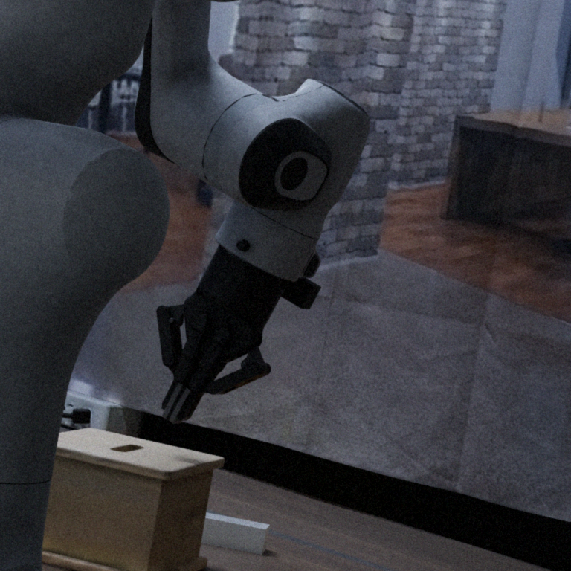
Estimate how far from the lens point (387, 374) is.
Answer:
7.9 feet
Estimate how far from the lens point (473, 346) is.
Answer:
7.6 feet
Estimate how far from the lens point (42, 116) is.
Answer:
4.6 feet
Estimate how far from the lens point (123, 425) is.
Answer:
8.8 feet
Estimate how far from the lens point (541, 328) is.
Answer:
7.4 feet
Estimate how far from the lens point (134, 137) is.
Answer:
8.8 feet
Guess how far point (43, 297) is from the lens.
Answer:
4.3 feet
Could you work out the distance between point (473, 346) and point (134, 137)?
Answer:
2.1 feet
